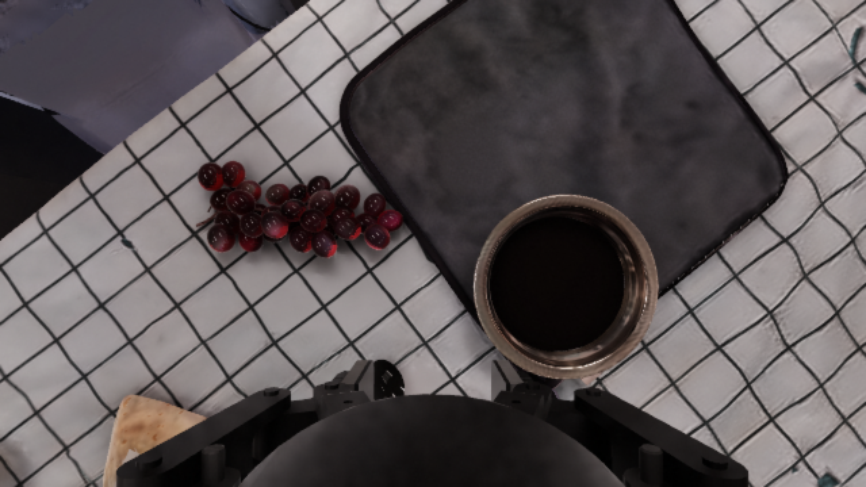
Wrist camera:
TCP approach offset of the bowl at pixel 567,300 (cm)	15.6
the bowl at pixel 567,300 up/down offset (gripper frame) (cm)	up 1.7
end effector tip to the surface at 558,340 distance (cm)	18.4
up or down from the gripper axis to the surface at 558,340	down
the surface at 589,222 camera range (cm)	34.2
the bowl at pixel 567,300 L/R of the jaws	right
